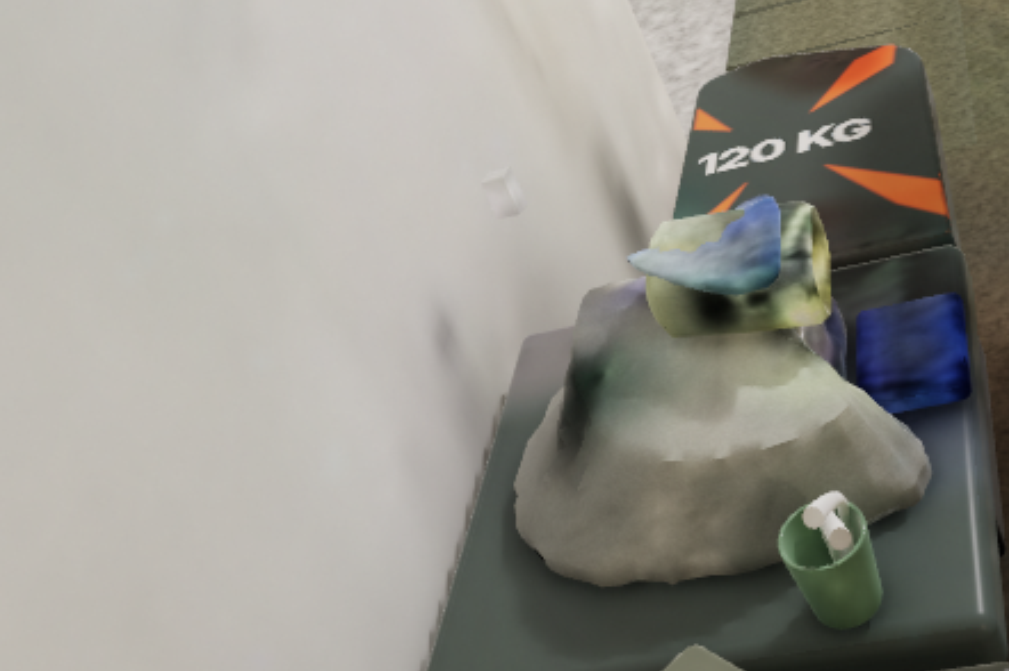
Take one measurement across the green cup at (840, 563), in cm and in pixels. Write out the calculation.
Real size ≈ 5.4 cm
Opposite edges: (792, 575), (874, 555)
Apparent size = √((874 - 792)² + (575 - 555)²) = 84 px
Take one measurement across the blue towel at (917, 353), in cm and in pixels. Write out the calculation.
Real size ≈ 8.8 cm
Opposite edges: (856, 365), (967, 344)
Apparent size = √((967 - 856)² + (365 - 344)²) = 113 px
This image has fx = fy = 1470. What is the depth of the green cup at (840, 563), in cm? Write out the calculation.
Depth = focal length × real size / apparent size = 1470 × 5.4 / 84 = 94.5 cm
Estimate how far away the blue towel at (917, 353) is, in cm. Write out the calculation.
Depth = focal length × real size / apparent size = 1470 × 8.8 / 113 = 114.5 cm
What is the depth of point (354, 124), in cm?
123.1
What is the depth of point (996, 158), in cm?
211.6
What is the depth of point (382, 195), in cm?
124.8
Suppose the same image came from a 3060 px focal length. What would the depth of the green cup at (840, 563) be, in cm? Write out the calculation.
Depth = focal length × real size / apparent size = 3060 × 5.4 / 84 = 196.7 cm
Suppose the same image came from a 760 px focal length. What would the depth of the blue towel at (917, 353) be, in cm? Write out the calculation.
Depth = focal length × real size / apparent size = 760 × 8.8 / 113 = 59.2 cm
